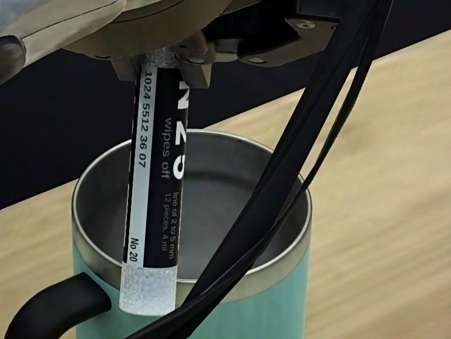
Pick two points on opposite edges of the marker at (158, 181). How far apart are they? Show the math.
Physical span: about 1.8 cm
Endpoints: (128, 180), (183, 183)
Span in pixels = sqrt((183 - 128)^2 + (183 - 180)^2) = 55 px
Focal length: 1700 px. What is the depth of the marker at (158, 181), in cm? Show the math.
Distance = focal length * physical span / span in pixels = 1700 * 1.8 / 55 = 55.6 cm
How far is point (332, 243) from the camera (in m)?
0.79
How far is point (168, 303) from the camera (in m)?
0.56
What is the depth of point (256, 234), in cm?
36.8
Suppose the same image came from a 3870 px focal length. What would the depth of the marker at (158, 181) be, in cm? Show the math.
Distance = focal length * physical span / span in pixels = 3870 * 1.8 / 55 = 126.7 cm
